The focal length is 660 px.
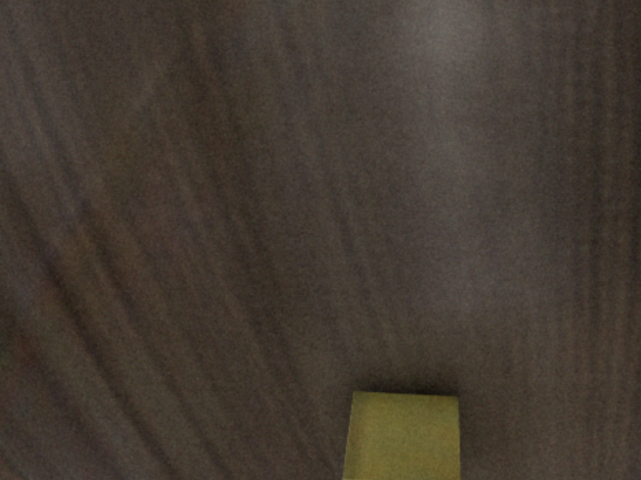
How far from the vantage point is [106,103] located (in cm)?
14.0

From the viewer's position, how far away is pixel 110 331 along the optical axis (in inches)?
7.11

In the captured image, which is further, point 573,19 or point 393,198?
point 393,198

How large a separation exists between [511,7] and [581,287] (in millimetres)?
71

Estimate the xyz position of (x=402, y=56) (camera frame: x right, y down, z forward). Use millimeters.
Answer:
(16, -36, 124)

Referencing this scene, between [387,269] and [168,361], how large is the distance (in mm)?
73

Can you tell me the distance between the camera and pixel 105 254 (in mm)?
165

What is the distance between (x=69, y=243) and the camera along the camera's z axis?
16.5 centimetres

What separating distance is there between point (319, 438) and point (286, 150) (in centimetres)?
9.6

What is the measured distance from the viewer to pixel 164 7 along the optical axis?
0.125 metres

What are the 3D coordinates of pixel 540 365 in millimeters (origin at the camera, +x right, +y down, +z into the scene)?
(57, 34, 164)

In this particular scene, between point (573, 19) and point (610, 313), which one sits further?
point (610, 313)

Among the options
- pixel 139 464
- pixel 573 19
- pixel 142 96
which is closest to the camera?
pixel 573 19

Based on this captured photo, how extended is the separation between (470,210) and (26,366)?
149 millimetres

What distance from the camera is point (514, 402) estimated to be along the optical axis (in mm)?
174

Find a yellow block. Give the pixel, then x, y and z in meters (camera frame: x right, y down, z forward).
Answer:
(419, 456), at (0.024, 0.054, 0.158)

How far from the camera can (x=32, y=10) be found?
0.426ft

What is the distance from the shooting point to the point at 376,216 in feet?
0.477
